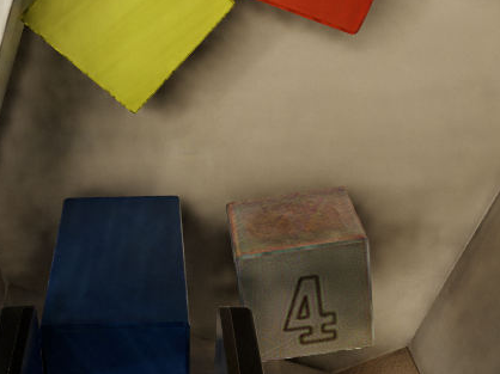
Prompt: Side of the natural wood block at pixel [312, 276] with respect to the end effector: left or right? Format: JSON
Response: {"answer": "right"}

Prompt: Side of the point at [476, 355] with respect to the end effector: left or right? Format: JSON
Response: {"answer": "right"}

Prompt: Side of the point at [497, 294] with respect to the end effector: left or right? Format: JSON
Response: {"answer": "right"}

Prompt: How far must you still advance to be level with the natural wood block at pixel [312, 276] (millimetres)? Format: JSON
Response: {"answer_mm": 28}

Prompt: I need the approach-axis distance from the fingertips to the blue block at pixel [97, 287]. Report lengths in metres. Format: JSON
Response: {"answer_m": 0.012}

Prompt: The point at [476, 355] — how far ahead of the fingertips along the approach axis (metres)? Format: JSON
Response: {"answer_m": 0.027}

